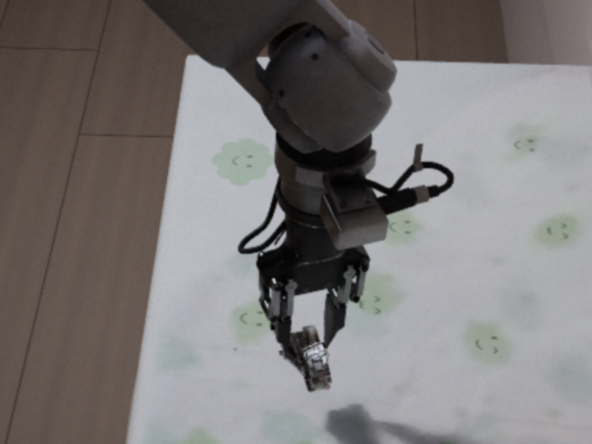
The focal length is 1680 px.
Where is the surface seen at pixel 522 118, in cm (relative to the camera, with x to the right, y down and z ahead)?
(25.8, -11.8, 191.2)

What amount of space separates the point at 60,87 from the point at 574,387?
156.9 centimetres

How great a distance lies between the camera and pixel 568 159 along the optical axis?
1.85m

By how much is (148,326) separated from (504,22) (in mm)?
1634

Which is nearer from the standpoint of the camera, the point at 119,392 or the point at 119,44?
the point at 119,392

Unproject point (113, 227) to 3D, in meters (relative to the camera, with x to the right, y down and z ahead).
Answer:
(-0.281, 0.008, 2.600)

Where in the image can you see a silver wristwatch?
(307, 361)

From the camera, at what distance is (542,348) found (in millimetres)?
1593

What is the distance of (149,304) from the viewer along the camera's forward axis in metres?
1.65

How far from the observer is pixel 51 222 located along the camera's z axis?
2608 millimetres

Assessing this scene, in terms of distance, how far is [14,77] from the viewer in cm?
294.3

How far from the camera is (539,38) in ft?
8.45

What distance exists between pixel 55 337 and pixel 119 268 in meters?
0.18

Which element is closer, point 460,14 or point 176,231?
point 176,231

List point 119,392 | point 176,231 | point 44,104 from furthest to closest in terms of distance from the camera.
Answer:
point 44,104
point 119,392
point 176,231

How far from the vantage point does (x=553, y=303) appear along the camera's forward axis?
1648 millimetres

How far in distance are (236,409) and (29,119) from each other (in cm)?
141.4

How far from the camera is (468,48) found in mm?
3041
